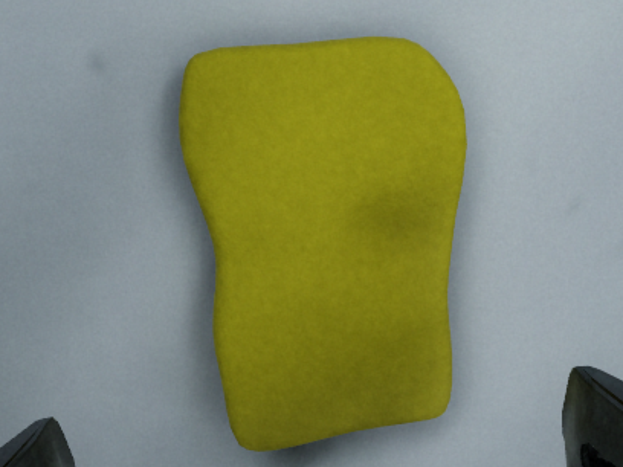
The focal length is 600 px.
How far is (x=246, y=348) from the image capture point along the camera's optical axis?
5.53 inches

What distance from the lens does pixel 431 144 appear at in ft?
0.44

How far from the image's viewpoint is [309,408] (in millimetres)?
144

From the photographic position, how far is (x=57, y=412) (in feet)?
0.54

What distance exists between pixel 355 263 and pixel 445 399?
0.133 feet

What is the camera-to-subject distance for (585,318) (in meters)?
0.17

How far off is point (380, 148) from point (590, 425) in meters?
0.07

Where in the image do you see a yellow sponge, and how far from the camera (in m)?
[355, 331], 0.141 m

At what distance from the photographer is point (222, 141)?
131mm

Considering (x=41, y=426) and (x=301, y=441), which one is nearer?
(x=41, y=426)

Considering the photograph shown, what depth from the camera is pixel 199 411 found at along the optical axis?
0.17m

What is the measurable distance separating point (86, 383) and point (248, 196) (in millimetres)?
76

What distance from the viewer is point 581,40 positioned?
149mm

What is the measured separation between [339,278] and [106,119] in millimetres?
69

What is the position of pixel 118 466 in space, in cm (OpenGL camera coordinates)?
(-5.6, -6.8, -16.9)

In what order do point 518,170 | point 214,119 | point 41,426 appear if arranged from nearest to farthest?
point 41,426 → point 214,119 → point 518,170

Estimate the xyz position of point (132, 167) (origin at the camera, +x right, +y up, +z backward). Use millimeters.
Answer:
(-45, 16, -150)

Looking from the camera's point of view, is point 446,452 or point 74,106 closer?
point 74,106
